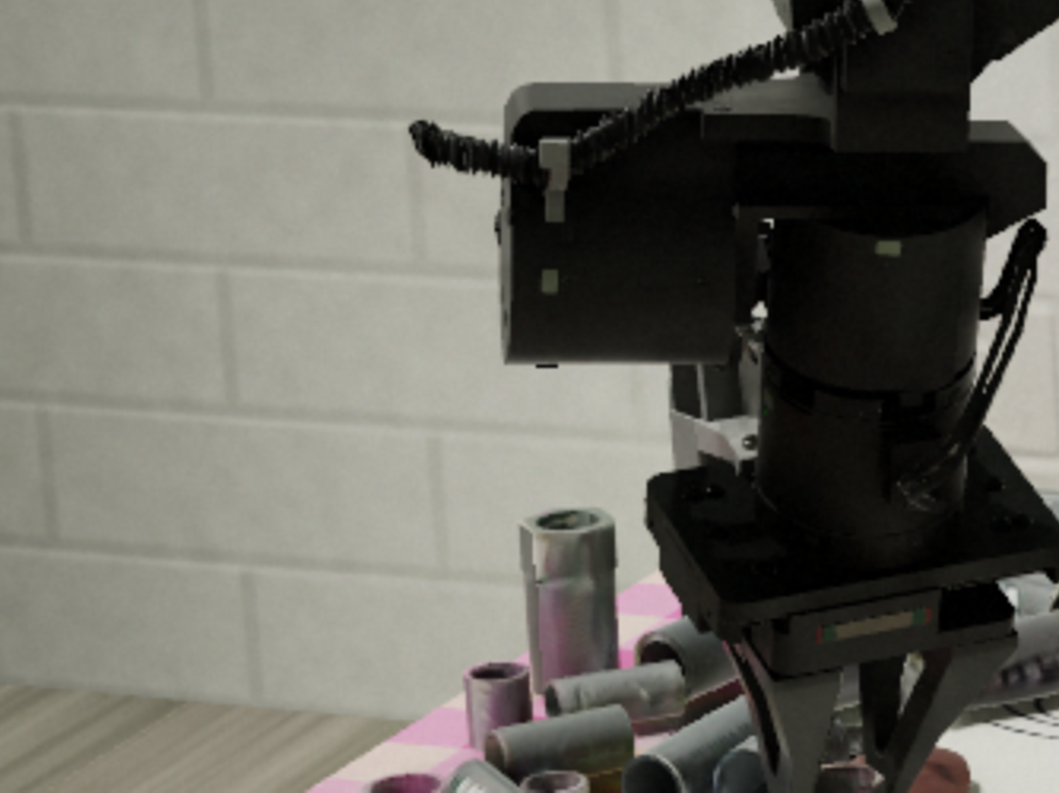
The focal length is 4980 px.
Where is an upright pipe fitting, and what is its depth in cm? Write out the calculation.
Location: (578, 563)
Edges: (526, 603), (617, 600)
Size in pixels = sqrt((617 - 526)^2 + (603 - 600)^2) = 91 px
Real size ≈ 3.2 cm
Distance from the camera = focal length * real size / size in pixels = 4980 * 3.2 / 91 = 175.1 cm
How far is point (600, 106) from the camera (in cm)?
128.5
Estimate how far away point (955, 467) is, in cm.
129.5
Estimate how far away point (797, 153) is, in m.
1.297
